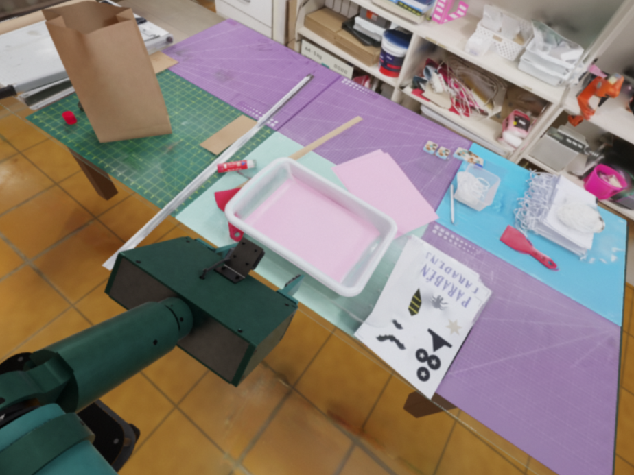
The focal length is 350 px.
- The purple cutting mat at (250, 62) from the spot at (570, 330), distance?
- ~143.3 centimeters
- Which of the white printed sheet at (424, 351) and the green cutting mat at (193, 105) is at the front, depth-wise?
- the white printed sheet
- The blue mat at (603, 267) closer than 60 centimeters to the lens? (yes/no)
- no
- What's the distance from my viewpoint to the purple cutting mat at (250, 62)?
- ~136.8 centimeters
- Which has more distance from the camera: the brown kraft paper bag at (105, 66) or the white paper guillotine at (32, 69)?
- the white paper guillotine
